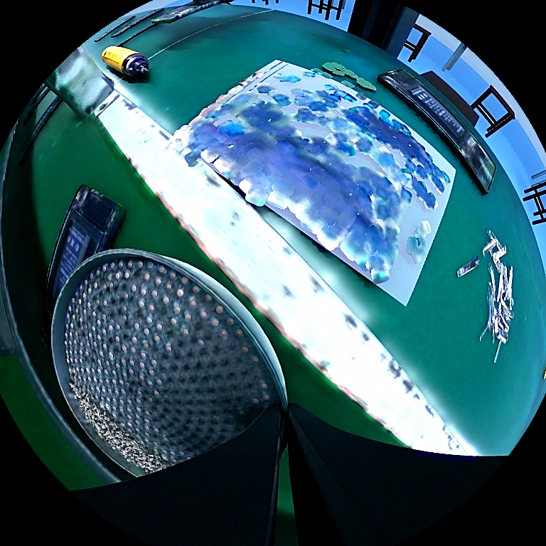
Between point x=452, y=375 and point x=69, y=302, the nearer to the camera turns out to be point x=69, y=302.
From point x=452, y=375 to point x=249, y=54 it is 14.2 in.
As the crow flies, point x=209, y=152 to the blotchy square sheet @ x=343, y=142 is 3.5 in.
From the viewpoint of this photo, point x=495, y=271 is 4.5 in away.
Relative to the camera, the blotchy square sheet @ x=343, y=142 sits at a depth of 4.5 in.
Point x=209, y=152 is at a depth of 4.3 in.
